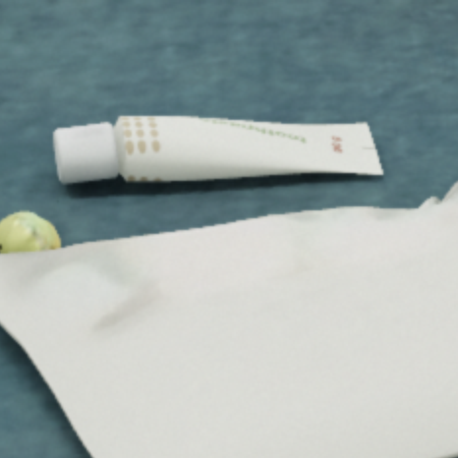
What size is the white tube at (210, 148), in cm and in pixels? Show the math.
Actual size ≈ 15.3 cm
Opposite edges: (116, 148), (375, 148)
Apparent size = 375 - 116 = 259 px
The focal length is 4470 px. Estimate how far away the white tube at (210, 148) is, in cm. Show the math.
Depth = focal length * actual size / apparent size = 4470 * 15.3 / 259 = 264.1 cm
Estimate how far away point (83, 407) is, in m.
2.357
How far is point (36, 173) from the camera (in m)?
2.565
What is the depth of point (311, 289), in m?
2.416
